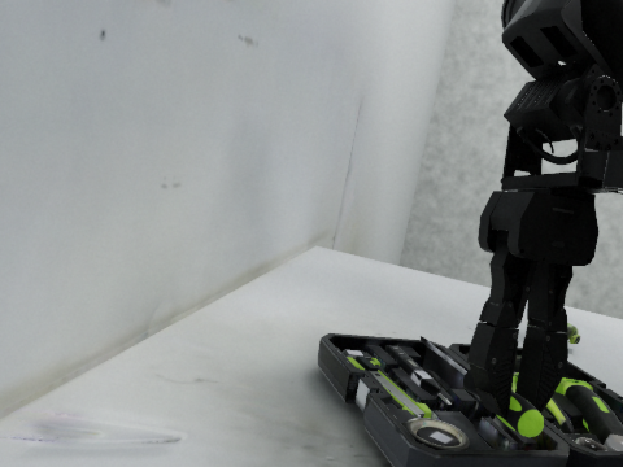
### How far away from the viewer does the black voltage tester at (418,372) sit? (Unit: cm)
approx. 66.4 cm

### How far from pixel (541,123) is the black voltage tester at (418,372)? (Unit: cm)
approx. 26.9 cm

### Report the point-to-point distance between pixel (403,404) and pixel (550,327). (Unit: cm)
approx. 14.8 cm

### Find the depth of pixel (541,123). (Unit: cm)
approx. 56.3 cm

### Measure the straight-line distance from pixel (563,104) to pixel (512,357). (Unit: cm)
approx. 20.9 cm

### Say the depth of pixel (512,357). (Unit: cm)
approx. 54.2 cm

### Compute the depth of pixel (611,17) in camera coordinates. (Unit: cm)
approx. 54.1 cm

